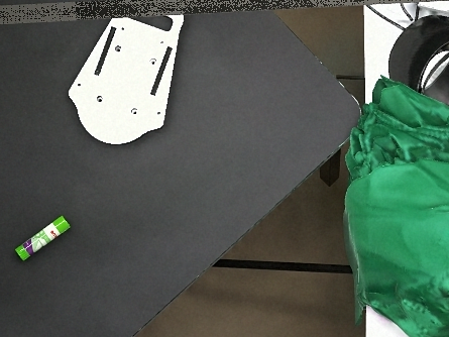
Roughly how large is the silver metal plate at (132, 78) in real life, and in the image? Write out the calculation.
True size ≈ 23.8 cm
Edge pixels: (109, 144), (133, 20)
Size in the image = √((133 − 109)² + (144 − 20)²) = 126 px
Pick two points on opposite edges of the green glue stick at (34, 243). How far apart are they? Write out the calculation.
True size ≈ 8.5 cm
Edge pixels: (19, 255), (56, 228)
Size in the image = √((56 − 19)² + (255 − 228)²) = 46 px
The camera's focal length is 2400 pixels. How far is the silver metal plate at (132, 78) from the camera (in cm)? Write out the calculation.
Distance from the camera = focal length × true size ÷ size in the image = 2400 × 23.8 ÷ 126 = 453.3 cm
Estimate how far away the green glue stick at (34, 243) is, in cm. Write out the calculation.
Distance from the camera = focal length × true size ÷ size in the image = 2400 × 8.5 ÷ 46 = 443.5 cm
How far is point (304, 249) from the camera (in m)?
5.16
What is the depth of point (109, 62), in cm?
448.1
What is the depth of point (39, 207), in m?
4.47
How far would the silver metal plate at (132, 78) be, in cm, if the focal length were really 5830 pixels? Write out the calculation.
Distance from the camera = focal length × true size ÷ size in the image = 5830 × 23.8 ÷ 126 = 1101.2 cm
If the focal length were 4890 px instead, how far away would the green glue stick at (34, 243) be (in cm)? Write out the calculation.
Distance from the camera = focal length × true size ÷ size in the image = 4890 × 8.5 ÷ 46 = 903.6 cm
